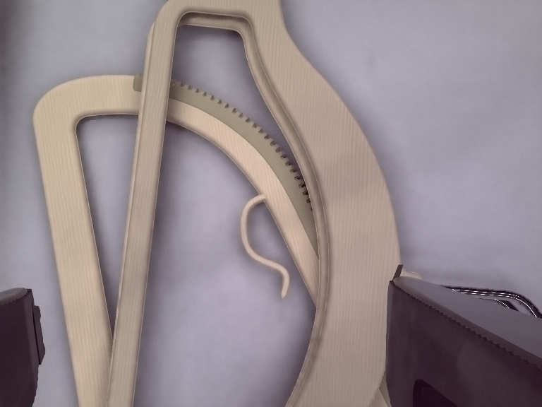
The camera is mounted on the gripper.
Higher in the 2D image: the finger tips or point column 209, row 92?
Point column 209, row 92 is higher in the 2D image.

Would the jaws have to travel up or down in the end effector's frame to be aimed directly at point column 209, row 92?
In the end effector's frame, pointing straight at point column 209, row 92 requires the gripper to move up.

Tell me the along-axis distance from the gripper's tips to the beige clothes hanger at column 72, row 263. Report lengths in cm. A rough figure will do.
6 cm from the fingertips.

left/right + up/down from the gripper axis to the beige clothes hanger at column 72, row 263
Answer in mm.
It's 45 mm to the left and 22 mm down.

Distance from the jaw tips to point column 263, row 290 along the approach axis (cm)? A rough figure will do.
Approximately 7 cm.

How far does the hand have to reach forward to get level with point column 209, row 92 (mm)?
96 mm more.

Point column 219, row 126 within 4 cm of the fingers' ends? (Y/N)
N.

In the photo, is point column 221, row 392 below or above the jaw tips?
Point column 221, row 392 appears below the jaw tips in the photo.

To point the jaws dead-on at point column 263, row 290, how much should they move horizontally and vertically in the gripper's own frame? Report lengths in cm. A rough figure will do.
The alignment correction needed for point column 263, row 290 in the gripper's frame is 1 cm to the right and 3 cm down.

